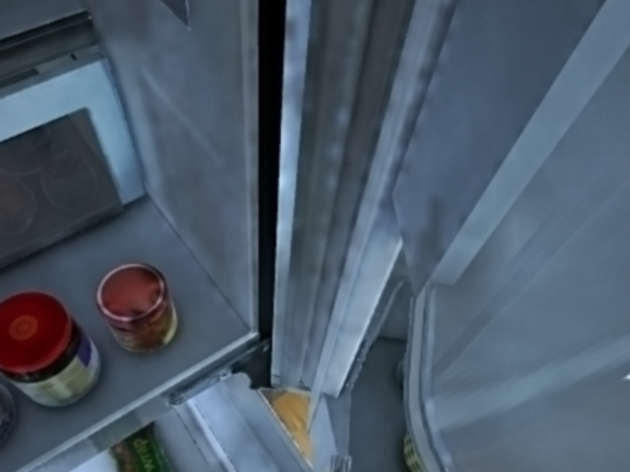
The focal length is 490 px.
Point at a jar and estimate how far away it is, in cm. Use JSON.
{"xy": [119, 298], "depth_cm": 41.2}
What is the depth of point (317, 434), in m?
0.348
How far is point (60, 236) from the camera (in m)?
0.511
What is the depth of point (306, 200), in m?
0.228
